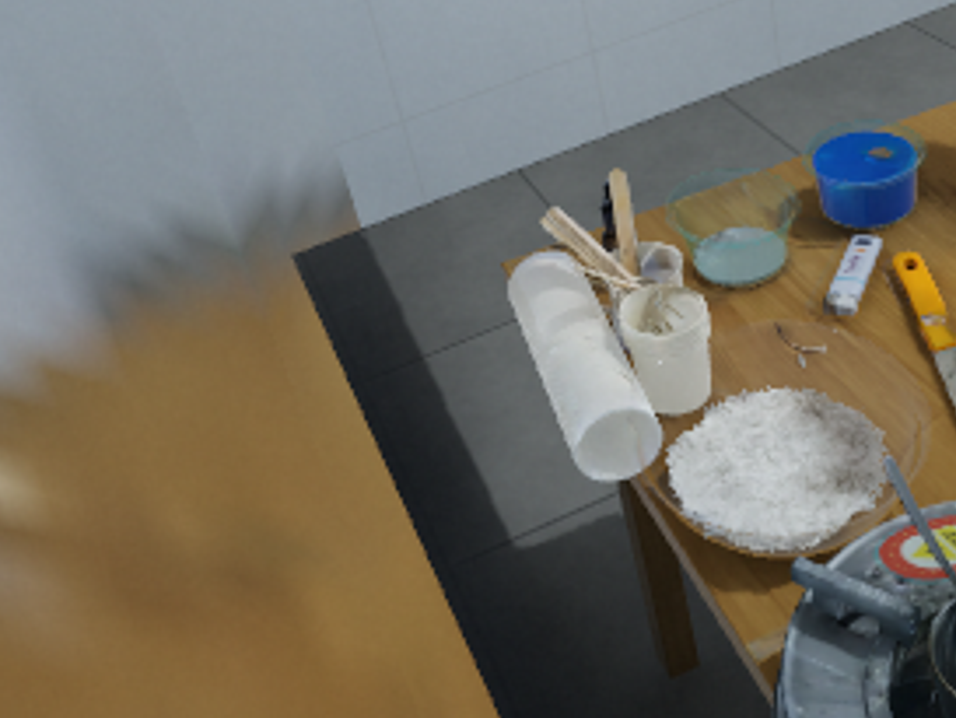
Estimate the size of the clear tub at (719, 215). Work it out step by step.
True size ~ 9.9 cm
Edges: (668, 227), (791, 227)
Apparent size = 791 - 668 = 123 px
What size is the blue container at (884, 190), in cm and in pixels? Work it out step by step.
True size ~ 8.8 cm
Edges: (808, 173), (917, 173)
Apparent size = 917 - 808 = 109 px
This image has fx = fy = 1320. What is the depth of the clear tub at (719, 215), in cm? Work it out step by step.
Distance from the camera = focal length * true size / apparent size = 1320 * 9.9 / 123 = 106.2 cm
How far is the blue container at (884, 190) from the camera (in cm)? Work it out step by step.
Distance from the camera = focal length * true size / apparent size = 1320 * 8.8 / 109 = 106.6 cm
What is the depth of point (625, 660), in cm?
139.6
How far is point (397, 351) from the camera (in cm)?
193.1
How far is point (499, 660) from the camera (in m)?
1.429
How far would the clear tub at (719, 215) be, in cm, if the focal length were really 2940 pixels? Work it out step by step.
Distance from the camera = focal length * true size / apparent size = 2940 * 9.9 / 123 = 236.6 cm
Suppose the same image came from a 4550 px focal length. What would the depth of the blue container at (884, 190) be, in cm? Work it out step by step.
Distance from the camera = focal length * true size / apparent size = 4550 * 8.8 / 109 = 367.3 cm
